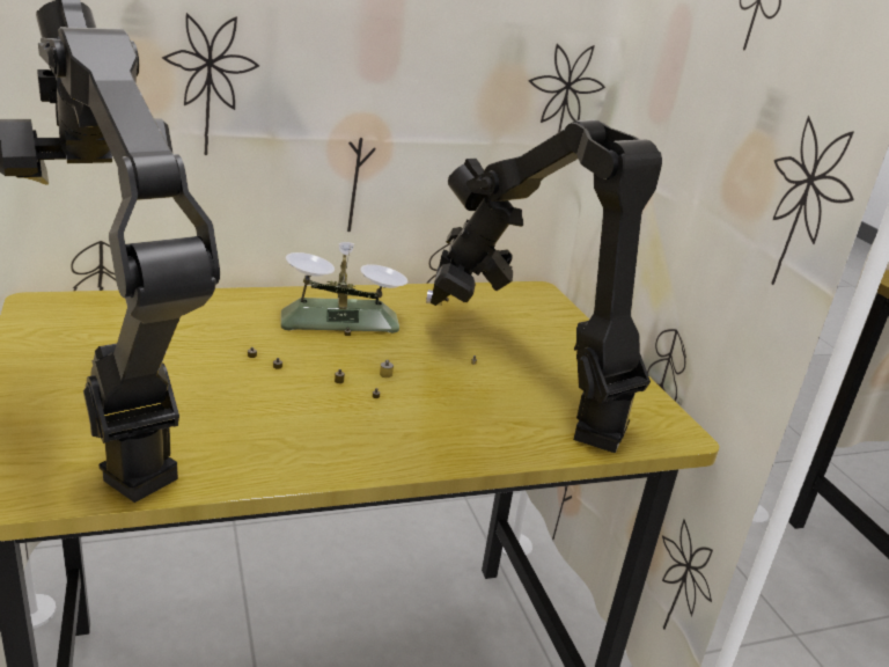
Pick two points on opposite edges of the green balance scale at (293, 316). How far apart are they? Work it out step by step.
Actual size: about 14.6 cm
Edges: (339, 330), (341, 242)
Size in the image = sqrt((341 - 339)^2 + (330 - 242)^2) = 88 px
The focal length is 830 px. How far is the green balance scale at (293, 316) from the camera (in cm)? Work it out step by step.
Distance = focal length * actual size / size in the image = 830 * 14.6 / 88 = 137.7 cm
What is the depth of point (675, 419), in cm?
126.0
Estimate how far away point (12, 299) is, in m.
1.359
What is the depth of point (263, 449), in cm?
107.6
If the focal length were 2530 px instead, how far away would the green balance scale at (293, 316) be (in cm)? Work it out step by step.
Distance = focal length * actual size / size in the image = 2530 * 14.6 / 88 = 419.8 cm
